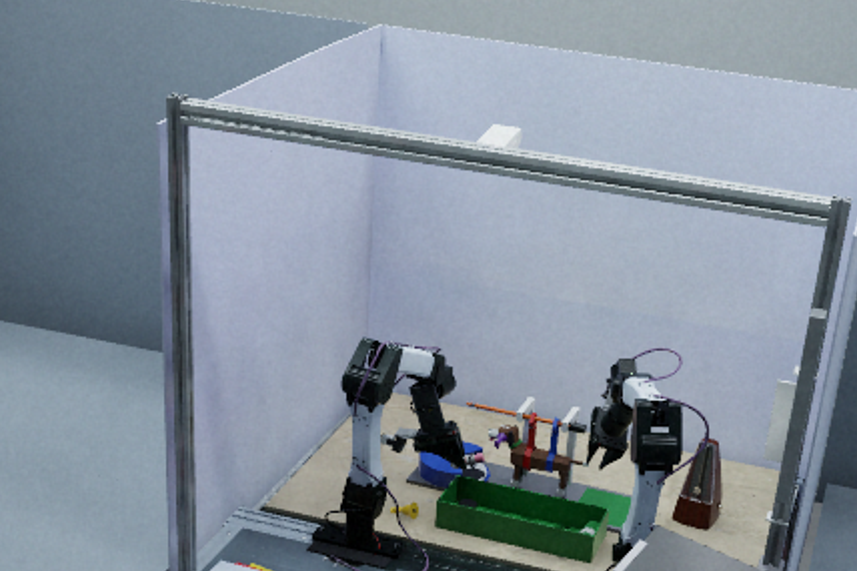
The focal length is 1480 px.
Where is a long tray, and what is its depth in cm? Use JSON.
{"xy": [523, 525], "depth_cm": 325.7}
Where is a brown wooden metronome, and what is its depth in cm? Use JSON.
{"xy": [687, 513], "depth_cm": 341.1}
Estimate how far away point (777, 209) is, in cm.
236.3
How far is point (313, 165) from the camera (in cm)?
336.7
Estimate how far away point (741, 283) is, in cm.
353.1
